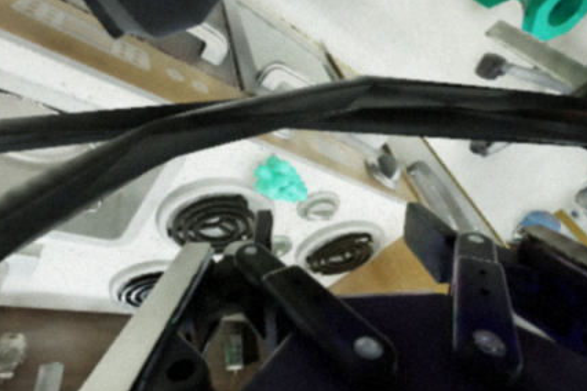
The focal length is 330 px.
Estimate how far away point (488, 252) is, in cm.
10.8
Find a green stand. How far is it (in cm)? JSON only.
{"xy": [550, 6], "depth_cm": 65.9}
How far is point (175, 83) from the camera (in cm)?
30.4
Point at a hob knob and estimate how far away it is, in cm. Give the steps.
Location: (314, 211)
Edges: (306, 209), (334, 209)
Apparent size = 334 - 306 = 28 px
True size ≈ 3.5 cm
Depth = focal length * true size / apparent size = 330 * 3.5 / 28 = 41.2 cm
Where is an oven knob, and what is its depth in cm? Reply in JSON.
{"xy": [390, 168], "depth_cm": 44.8}
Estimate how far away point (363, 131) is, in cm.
4.2
